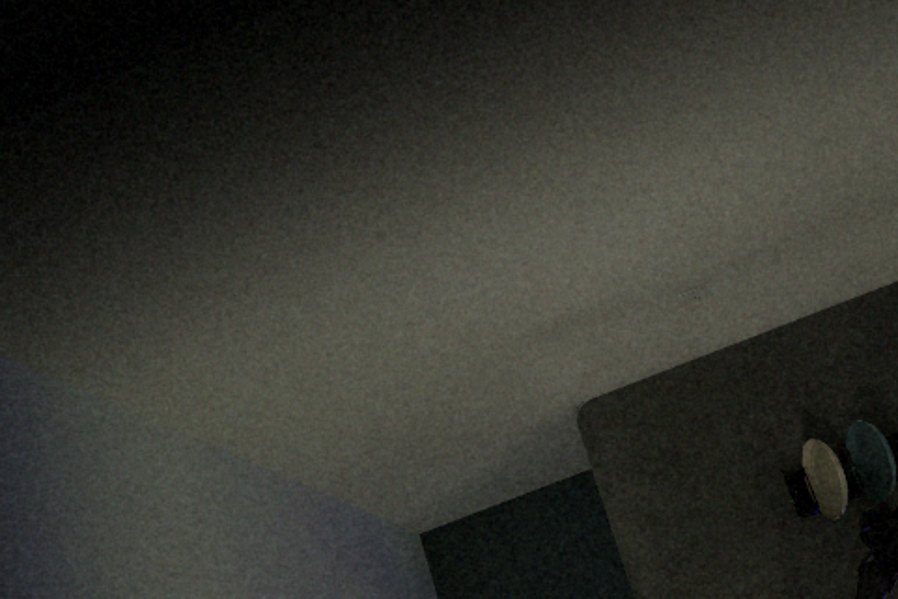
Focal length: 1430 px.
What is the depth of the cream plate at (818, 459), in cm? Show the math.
Actual span ≈ 19.3 cm
Edge pixels: (812, 438), (838, 516)
Span in pixels = √((838 - 812)² + (516 - 438)²) = 82 px
Distance = focal length × actual span / span in pixels = 1430 × 19.3 / 82 = 336.6 cm
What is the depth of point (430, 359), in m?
3.03
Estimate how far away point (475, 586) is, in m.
4.35
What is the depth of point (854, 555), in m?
3.44
